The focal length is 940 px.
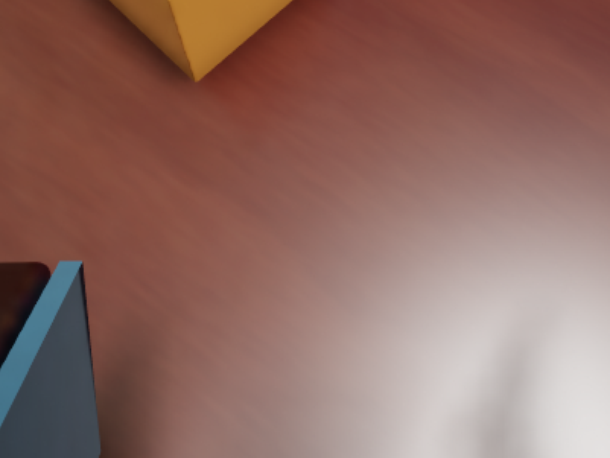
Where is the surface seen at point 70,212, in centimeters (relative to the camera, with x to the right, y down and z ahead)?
(-4.1, -0.3, 16.5)

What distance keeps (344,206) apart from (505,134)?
0.103ft

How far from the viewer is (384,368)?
154 mm

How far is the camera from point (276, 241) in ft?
0.531

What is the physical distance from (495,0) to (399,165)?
0.038 metres

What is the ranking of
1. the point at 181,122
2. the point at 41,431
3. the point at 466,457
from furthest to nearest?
the point at 181,122, the point at 466,457, the point at 41,431

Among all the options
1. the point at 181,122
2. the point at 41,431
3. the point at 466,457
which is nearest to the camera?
the point at 41,431

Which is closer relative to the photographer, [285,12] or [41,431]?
[41,431]

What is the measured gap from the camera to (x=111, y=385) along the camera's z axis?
0.510 ft

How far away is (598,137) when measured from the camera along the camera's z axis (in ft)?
0.542

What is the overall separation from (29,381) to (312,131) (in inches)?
4.22

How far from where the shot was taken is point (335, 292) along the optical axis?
0.520 feet

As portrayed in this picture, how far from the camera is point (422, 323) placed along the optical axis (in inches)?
6.16

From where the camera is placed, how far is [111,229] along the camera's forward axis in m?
0.164

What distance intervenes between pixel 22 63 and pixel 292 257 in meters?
0.064

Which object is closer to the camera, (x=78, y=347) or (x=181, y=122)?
(x=78, y=347)

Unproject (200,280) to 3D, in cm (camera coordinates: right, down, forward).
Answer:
(-1.8, 0.9, 16.0)

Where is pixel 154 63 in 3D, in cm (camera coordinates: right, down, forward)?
(-2.8, -3.1, 17.4)

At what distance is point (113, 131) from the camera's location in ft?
0.557

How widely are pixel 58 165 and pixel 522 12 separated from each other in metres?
0.089

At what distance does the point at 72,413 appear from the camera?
0.259 feet

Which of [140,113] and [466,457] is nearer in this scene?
[466,457]

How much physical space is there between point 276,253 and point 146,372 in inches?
1.15
